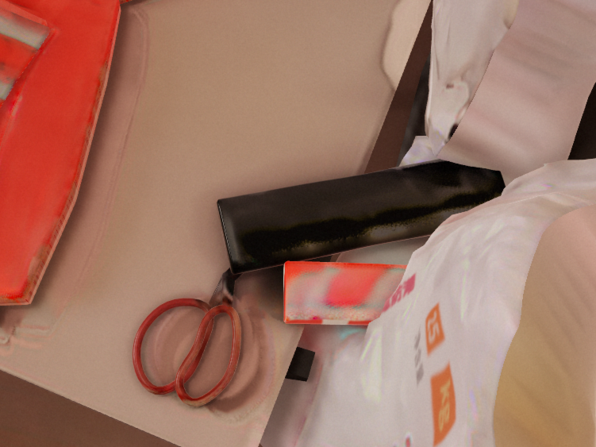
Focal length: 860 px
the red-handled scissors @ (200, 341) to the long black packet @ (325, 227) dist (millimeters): 182
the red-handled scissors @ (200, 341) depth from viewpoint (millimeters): 902
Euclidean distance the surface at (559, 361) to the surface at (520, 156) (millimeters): 361
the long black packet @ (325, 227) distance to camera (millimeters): 943
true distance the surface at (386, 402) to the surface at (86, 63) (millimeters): 503
